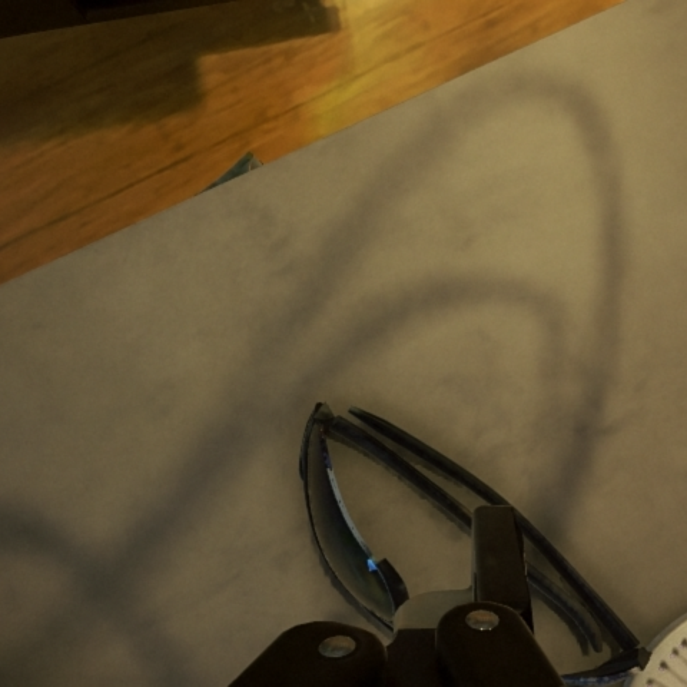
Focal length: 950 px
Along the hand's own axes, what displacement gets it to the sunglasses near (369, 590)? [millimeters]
53 mm left, 64 mm down and 107 mm forward, gripper frame.
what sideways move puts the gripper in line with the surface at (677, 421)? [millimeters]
Roughly 50 mm right.
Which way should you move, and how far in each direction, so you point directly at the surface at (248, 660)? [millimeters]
Approximately 96 mm left and 101 mm down.
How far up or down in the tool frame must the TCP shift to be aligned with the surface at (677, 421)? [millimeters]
For the arm to point straight at the surface at (677, 421), its up/down shift in the gripper's own frame is 27 mm down.
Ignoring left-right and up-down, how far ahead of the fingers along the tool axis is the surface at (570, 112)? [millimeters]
Roughly 178 mm ahead of the tips.
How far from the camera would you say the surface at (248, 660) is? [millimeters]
315 mm, roughly.
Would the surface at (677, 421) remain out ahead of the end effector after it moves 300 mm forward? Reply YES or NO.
NO
